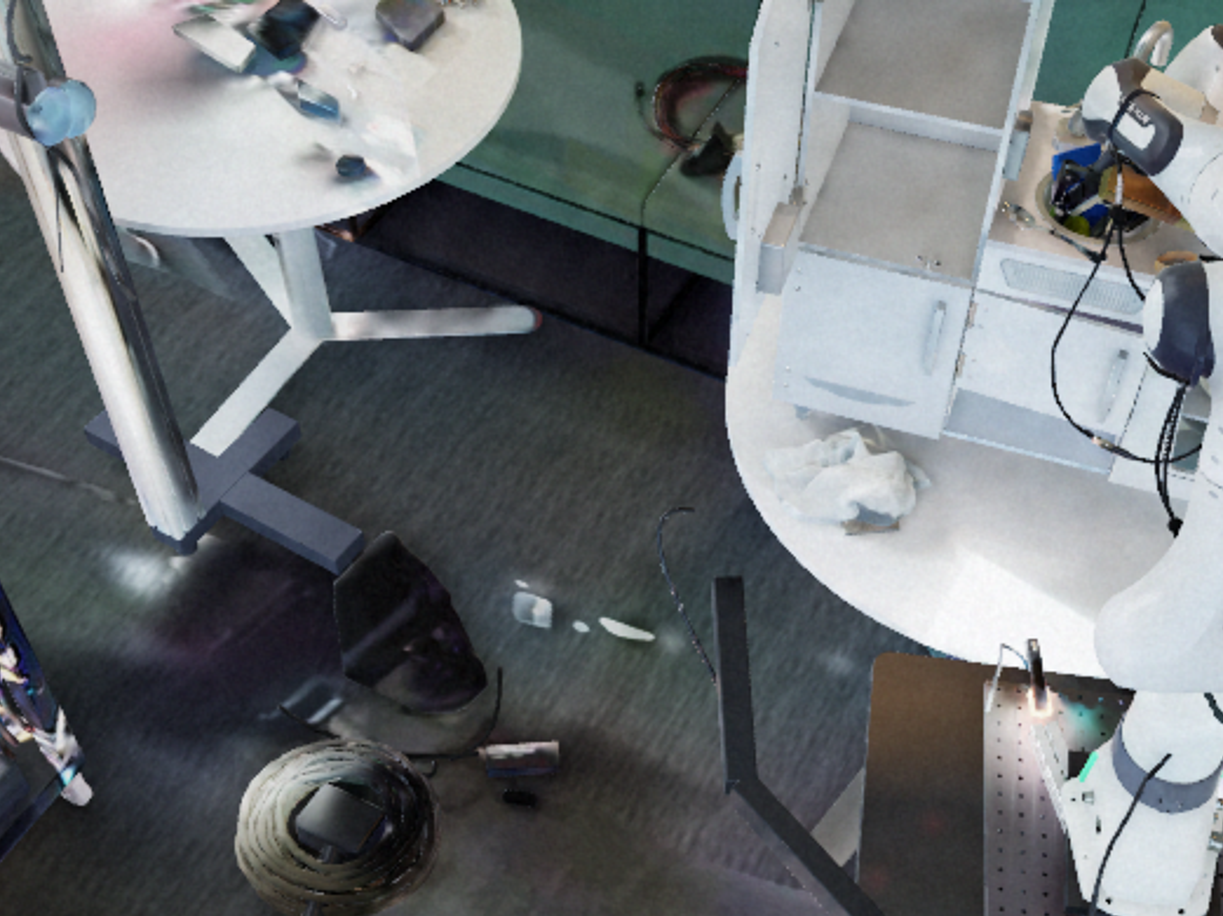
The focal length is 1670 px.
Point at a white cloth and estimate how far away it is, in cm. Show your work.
Position in the image: (883, 496)
Opposite edges: (775, 479), (929, 479)
Span in pixels = 929 - 775 = 154 px
Actual span ≈ 22.6 cm
Distance from the camera = focal length · actual span / span in pixels = 1670 · 22.6 / 154 = 245.1 cm
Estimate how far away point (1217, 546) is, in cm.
160.2
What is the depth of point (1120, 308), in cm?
214.3
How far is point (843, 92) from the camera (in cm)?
206.3
